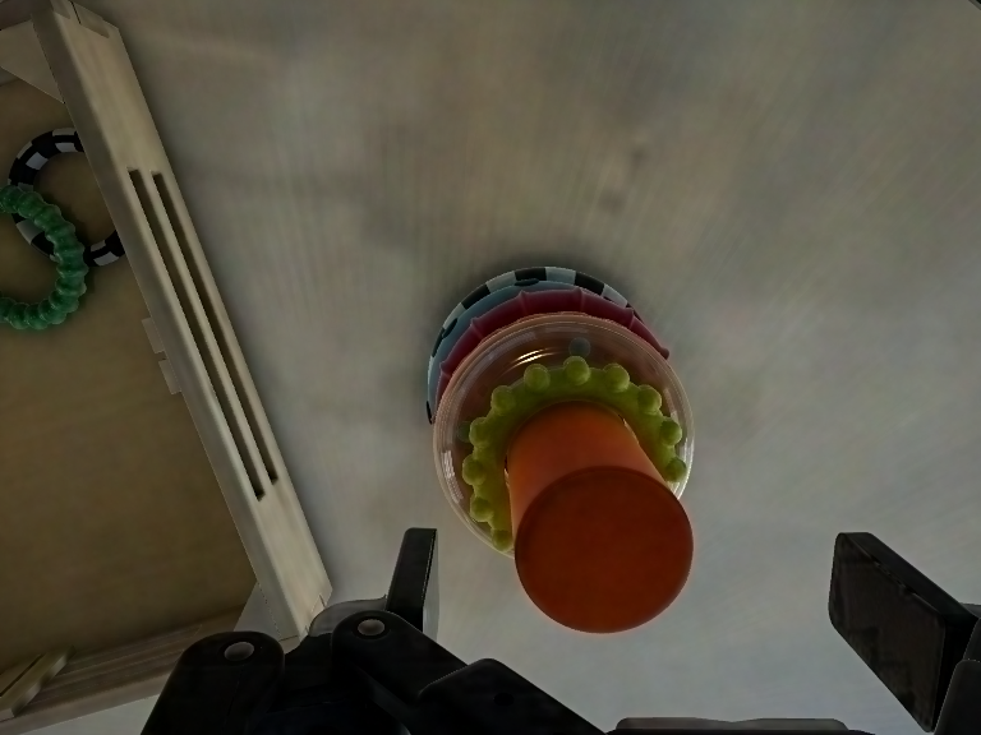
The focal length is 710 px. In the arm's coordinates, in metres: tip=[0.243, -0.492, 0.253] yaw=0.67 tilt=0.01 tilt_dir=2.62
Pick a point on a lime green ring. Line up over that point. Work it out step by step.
Lime green ring: at (484, 434)
Where the gripper would land: (558, 392)
Gap right in the image ≈ -0.033 m
Gap up in the image ≈ 0.013 m, ignoring height (the point only appears below the landing spot because of the viewpoint)
Image right, in the arm's axes = (cos(yaw), sin(yaw)) = (cos(0.67), sin(0.67)) = (0.784, 0.621)
Image up, in the arm's axes = (-sin(yaw), cos(yaw)) = (-0.621, 0.784)
Move = gap right * image right + gap up * image up = -0.033 * (0.784, 0.621) + 0.013 * (-0.621, 0.784) = (-0.034, -0.010) m
New position = tip + move = (0.243, -0.492) + (-0.034, -0.010) = (0.209, -0.502) m
Distance to move = sqrt((-0.034)^2 + (-0.010)^2) = 0.035 m
Lined up already (within 0.02 m)? 0.035 >= 0.02, so no
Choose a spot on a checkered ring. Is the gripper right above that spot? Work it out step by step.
Checkered ring: at (69, 141)
Where the gripper would land: (558, 392)
Gap right in the image ≈ -0.214 m
Gap up in the image ≈ 0.108 m
Image right, in the arm's axes = (cos(yaw), sin(yaw)) = (cos(0.67), sin(0.67)) = (0.784, 0.621)
Image up, in the arm's axes = (-sin(yaw), cos(yaw)) = (-0.621, 0.784)
Move = gap right * image right + gap up * image up = -0.214 * (0.784, 0.621) + 0.108 * (-0.621, 0.784) = (-0.235, -0.048) m
New position = tip + move = (0.243, -0.492) + (-0.235, -0.048) = (0.008, -0.540) m
Distance to move = sqrt((-0.235)^2 + (-0.048)^2) = 0.240 m
Lined up (within 0.02 m)? 0.240 >= 0.02, so no
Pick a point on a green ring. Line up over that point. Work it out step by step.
Green ring: at (10, 313)
Where the gripper would land: (558, 392)
Gap right in the image ≈ -0.247 m
Gap up in the image ≈ 0.033 m
Image right, in the arm's axes = (cos(yaw), sin(yaw)) = (cos(0.67), sin(0.67)) = (0.784, 0.621)
Image up, in the arm's axes = (-sin(yaw), cos(yaw)) = (-0.621, 0.784)
Move = gap right * image right + gap up * image up = -0.247 * (0.784, 0.621) + 0.033 * (-0.621, 0.784) = (-0.214, -0.128) m
New position = tip + move = (0.243, -0.492) + (-0.214, -0.128) = (0.029, -0.620) m
Distance to move = sqrt((-0.214)^2 + (-0.128)^2) = 0.249 m
Lined up already (within 0.02 m)? 0.249 >= 0.02, so no
